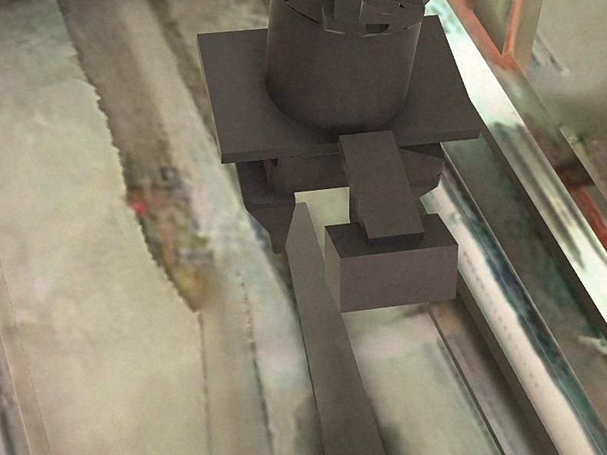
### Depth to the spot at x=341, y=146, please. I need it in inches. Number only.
17.6

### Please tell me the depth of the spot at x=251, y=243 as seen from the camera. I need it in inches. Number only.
24.4

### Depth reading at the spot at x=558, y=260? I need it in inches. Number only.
24.2

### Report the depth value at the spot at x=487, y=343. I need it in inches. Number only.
22.7

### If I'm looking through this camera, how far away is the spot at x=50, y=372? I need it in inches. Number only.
22.5

